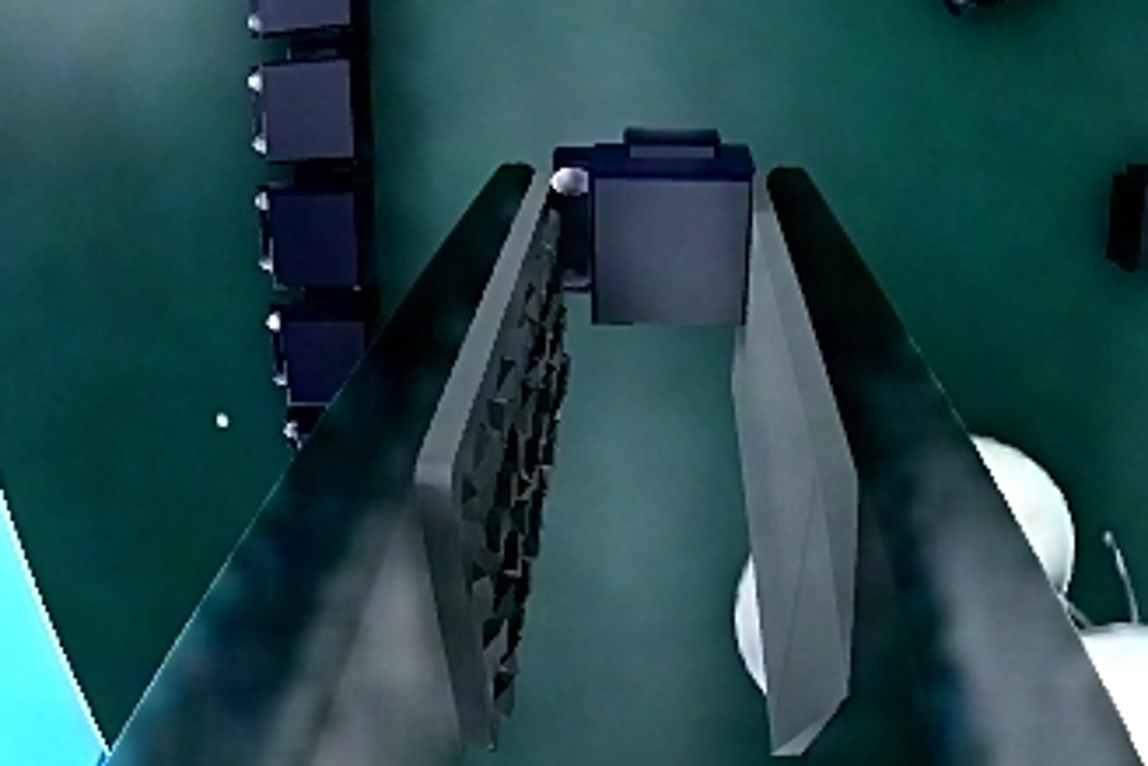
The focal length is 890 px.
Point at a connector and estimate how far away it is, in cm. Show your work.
Location: (687, 211)
Endpoints: (654, 130), (654, 325)
Apparent span = 325 − 130 = 195 px
True span ≈ 1.8 cm
Distance from the camera = focal length × true span / apparent span = 890 × 1.8 / 195 = 8.2 cm
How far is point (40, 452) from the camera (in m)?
0.147
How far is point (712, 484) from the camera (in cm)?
15.2
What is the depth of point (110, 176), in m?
0.133
